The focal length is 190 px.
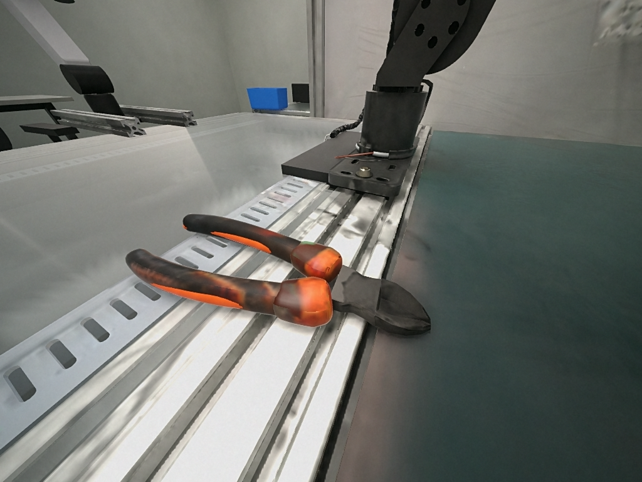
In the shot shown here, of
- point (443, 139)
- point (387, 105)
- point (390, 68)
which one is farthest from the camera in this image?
point (443, 139)

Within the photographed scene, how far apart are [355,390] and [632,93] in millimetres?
641

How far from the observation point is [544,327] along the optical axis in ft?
0.28

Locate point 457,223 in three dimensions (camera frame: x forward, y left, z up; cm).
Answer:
(14.6, -10.7, 1.4)

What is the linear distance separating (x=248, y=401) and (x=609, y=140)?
2.244 feet

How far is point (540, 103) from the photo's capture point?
364mm

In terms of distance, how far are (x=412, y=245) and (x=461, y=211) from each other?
7.1 cm

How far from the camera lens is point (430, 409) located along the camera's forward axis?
0.06 m

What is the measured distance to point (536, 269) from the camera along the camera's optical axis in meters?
0.11

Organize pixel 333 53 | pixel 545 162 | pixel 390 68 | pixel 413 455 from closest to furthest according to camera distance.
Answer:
pixel 413 455 < pixel 390 68 < pixel 545 162 < pixel 333 53

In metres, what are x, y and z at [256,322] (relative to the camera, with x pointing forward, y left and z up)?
(0.094, 0.032, -0.041)

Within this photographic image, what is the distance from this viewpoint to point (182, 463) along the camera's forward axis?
0.06m

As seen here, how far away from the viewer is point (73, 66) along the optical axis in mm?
397

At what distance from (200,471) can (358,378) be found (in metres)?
0.06

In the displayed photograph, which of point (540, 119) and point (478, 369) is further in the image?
point (540, 119)

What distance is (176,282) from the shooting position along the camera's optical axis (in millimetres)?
88

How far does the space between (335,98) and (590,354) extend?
24.62 inches

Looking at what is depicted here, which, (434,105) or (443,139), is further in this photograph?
(434,105)

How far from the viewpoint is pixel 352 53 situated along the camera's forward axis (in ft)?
1.46

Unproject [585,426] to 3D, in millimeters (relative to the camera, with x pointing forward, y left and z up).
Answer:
(61, -86, -60)

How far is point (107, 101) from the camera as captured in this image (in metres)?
0.44

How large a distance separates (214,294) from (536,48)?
0.61 m

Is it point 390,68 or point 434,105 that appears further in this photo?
point 434,105
